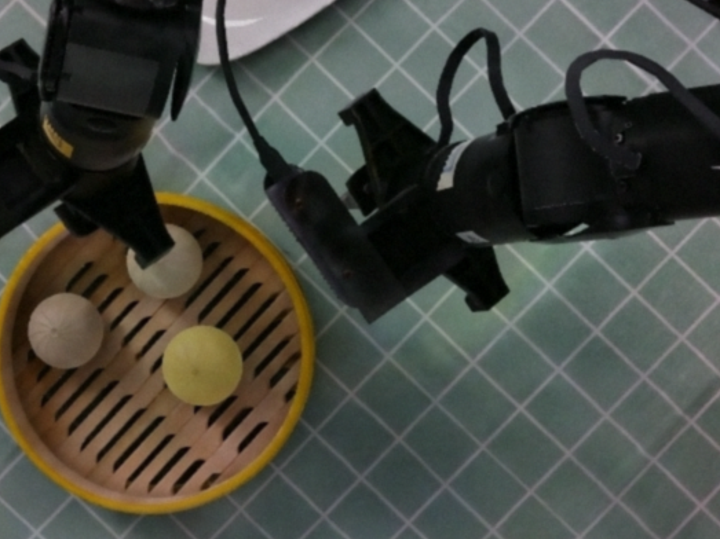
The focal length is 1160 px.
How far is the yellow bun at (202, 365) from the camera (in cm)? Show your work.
True span ≈ 5.4 cm
Endpoints: (202, 326), (202, 405)
Span in pixels = 405 − 326 = 79 px
Distance = focal length × true span / span in pixels = 1160 × 5.4 / 79 = 79.3 cm
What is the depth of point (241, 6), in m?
0.840
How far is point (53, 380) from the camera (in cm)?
82.4
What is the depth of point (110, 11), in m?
0.488
